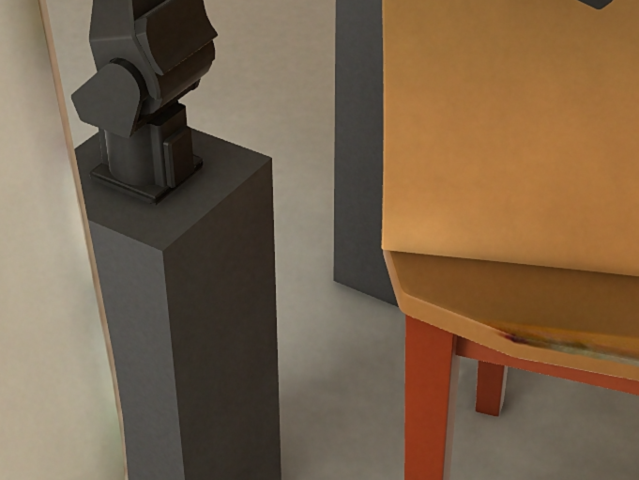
[INFO] camera distance the spot at column 257, row 97 minus the spot at column 600, row 195: 100.0 cm.
[INFO] the reddish brown wooden chair at column 634, row 340 observed depth: 85.2 cm.
[INFO] depth of the spot at column 89, row 2: 210.1 cm.
[INFO] distance camera to the spot at column 335, row 392: 139.8 cm.
[INFO] the spot at column 210, row 220 camera distance: 96.1 cm.
[INFO] Distance (the reddish brown wooden chair at column 634, row 340, the spot at column 89, row 2): 145.3 cm.
